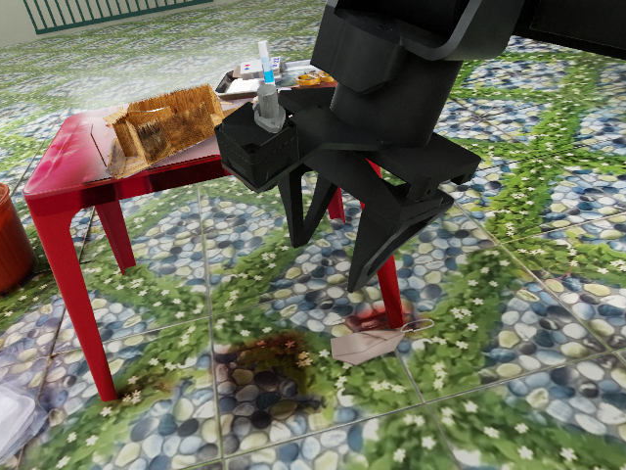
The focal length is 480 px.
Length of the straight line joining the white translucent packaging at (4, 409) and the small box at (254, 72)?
My estimate is 91.3 centimetres.
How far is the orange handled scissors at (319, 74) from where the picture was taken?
Roughly 103.4 centimetres.
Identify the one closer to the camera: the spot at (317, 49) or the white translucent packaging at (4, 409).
The spot at (317, 49) is closer to the camera.
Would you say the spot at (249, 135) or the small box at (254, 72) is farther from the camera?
That's the small box at (254, 72).
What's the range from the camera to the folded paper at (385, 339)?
Estimated at 106.6 centimetres.
